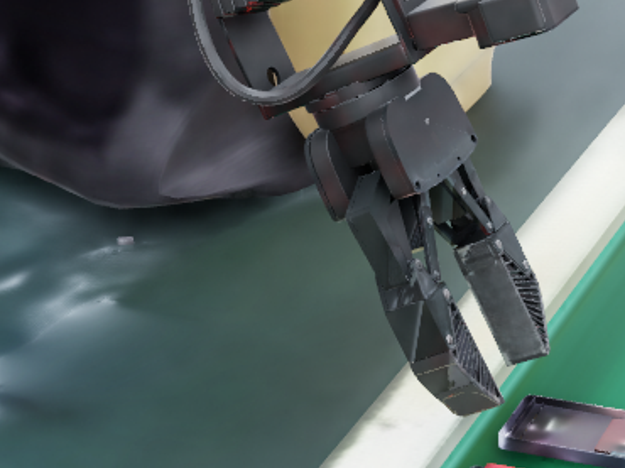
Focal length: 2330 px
### Point 538,301 from point 31,151, distance in feet? Just the number.
1.2

### Would you say point 380,282 lies more than 1.9 feet from where the camera is? Reply YES or NO.
YES

### Depth reading at point 31,151 in feet? Just the number.
4.7

### Please give distance of point 521,436 from point 544,414. Give it in feet. Just the number.
0.1

